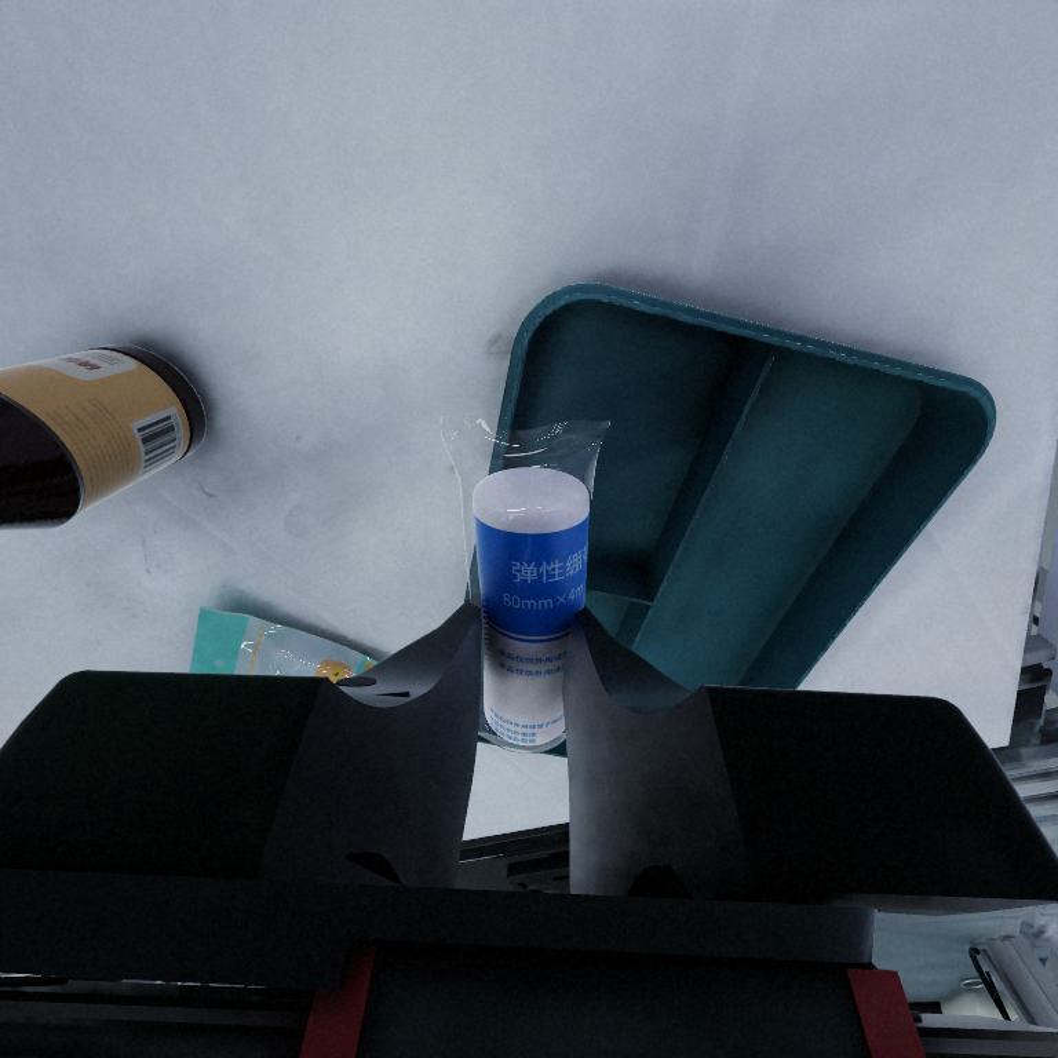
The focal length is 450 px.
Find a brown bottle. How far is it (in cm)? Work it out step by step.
Pixel: (131, 413)
Edge pixels: (76, 352), (108, 498)
Span in pixels = √((108 − 76)² + (498 − 352)²) = 149 px
True span ≈ 4.9 cm
Distance = focal length × true span ÷ span in pixels = 450 × 4.9 ÷ 149 = 14.8 cm
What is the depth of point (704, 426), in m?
0.174
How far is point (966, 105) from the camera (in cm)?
12.6
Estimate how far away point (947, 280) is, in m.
0.148
